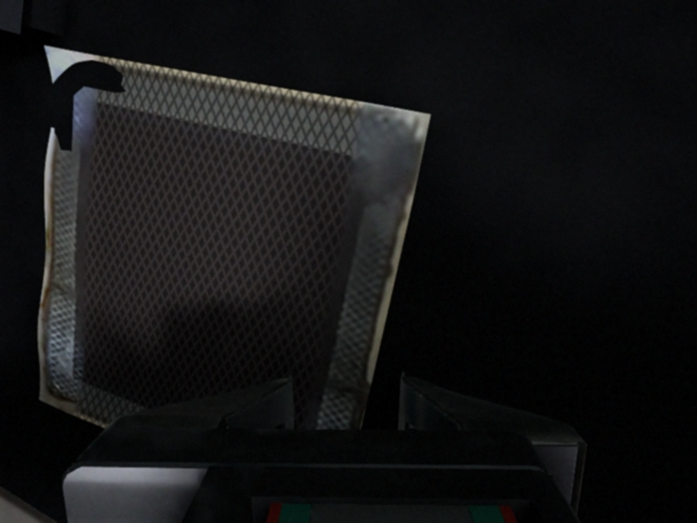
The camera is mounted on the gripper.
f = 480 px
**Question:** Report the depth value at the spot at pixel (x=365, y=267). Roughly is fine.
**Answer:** Close to 6 in.

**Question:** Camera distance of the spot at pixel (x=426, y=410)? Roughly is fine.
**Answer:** Its depth is about 4 in.

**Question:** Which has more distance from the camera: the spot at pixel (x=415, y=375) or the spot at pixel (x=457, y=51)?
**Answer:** The spot at pixel (x=415, y=375), I'd say.

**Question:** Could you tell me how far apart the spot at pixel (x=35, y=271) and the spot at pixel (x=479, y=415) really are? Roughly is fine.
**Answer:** It's about 8 in.

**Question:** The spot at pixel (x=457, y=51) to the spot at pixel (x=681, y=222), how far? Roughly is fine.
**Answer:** About 3 in, straight-line.

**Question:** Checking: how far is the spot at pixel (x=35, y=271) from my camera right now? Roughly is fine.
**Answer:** Estimated at 8 in.

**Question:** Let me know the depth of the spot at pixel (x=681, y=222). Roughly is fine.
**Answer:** I'd estimate 5 in.

